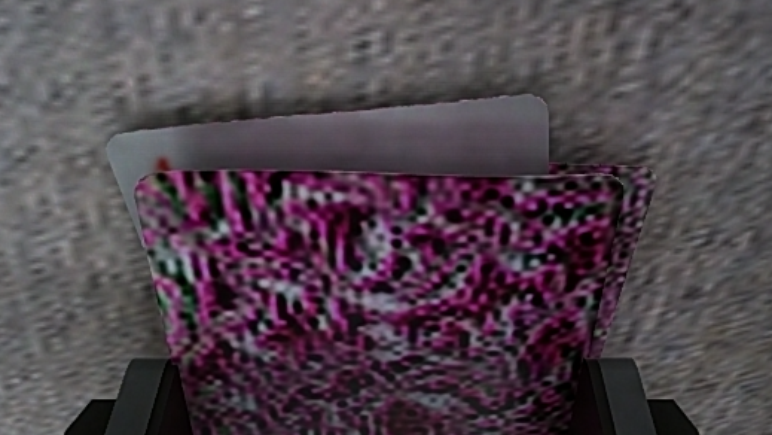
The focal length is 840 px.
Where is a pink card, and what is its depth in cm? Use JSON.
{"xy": [451, 374], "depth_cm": 11.7}
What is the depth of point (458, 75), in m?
0.108
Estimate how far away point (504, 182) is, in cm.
9.6
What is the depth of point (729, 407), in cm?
14.9
